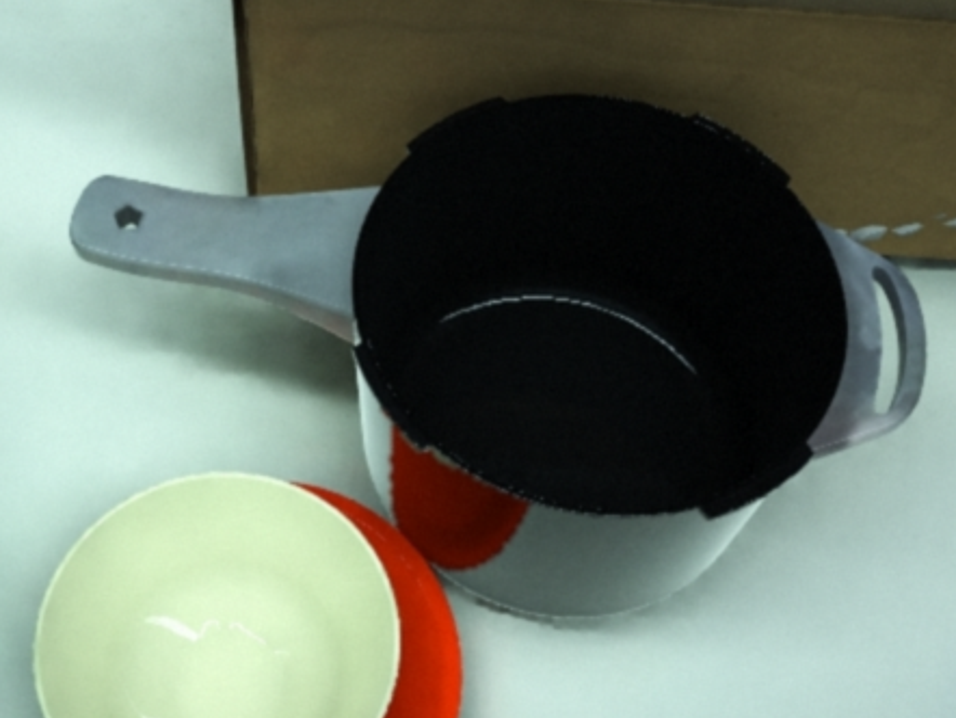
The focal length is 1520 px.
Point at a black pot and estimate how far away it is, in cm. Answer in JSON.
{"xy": [537, 245], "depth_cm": 43.3}
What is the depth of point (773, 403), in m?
0.393
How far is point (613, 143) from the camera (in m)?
0.396
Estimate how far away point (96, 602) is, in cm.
36.7
